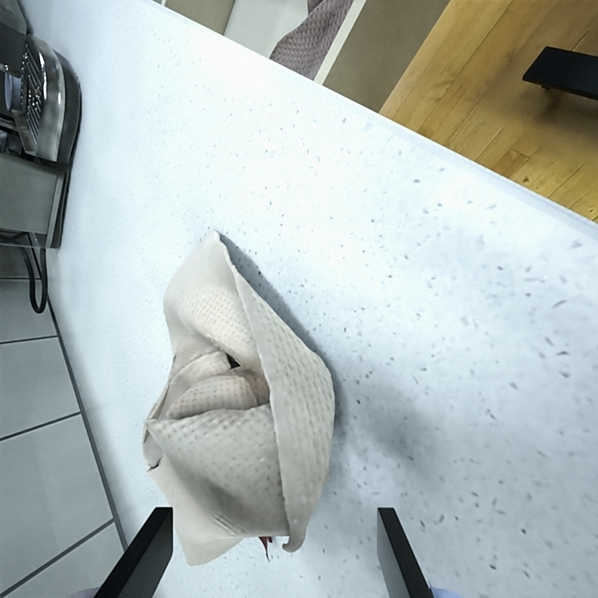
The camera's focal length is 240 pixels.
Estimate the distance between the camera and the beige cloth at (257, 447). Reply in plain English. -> The beige cloth at (257, 447) sits 11.1 cm from the camera.
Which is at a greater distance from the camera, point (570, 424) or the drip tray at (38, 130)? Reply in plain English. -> Between point (570, 424) and the drip tray at (38, 130), the greater distance from the camera belongs to the drip tray at (38, 130).
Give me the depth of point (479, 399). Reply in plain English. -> The camera sees point (479, 399) at a depth of 10.9 cm.
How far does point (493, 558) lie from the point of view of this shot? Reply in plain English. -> Point (493, 558) appears at a camera distance of 10.9 cm.
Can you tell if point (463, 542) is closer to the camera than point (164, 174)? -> Yes.
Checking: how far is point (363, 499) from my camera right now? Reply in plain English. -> The estimated depth of point (363, 499) from the camera is 14.4 cm.
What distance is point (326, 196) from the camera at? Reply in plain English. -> Relative to the camera, point (326, 196) sits at a depth of 14.7 cm.
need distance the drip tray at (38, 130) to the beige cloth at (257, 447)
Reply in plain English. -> Taking depth into account, the drip tray at (38, 130) and the beige cloth at (257, 447) are 57.8 cm apart.
